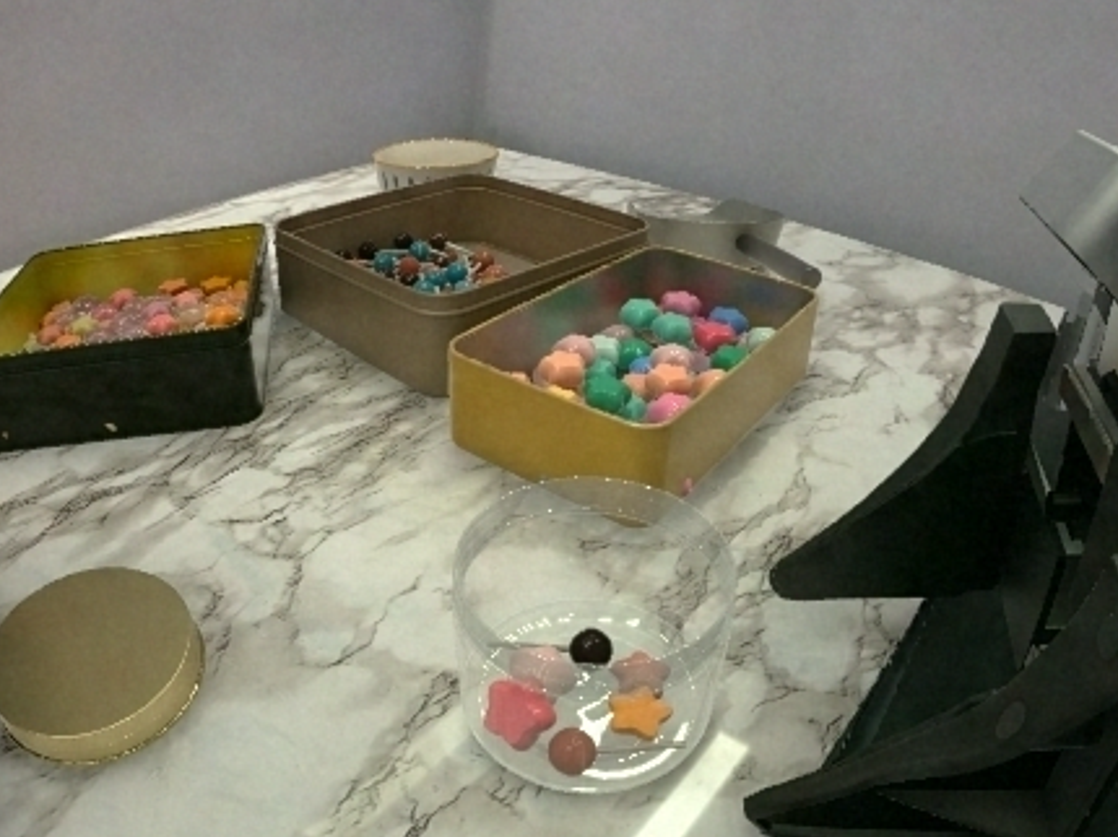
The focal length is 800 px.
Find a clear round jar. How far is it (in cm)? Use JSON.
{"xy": [622, 575], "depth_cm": 27.4}
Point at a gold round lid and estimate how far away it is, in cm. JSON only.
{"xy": [68, 656], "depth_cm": 21.8}
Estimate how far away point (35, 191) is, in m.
0.582
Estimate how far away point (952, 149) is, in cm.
66.6
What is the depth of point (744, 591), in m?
0.297
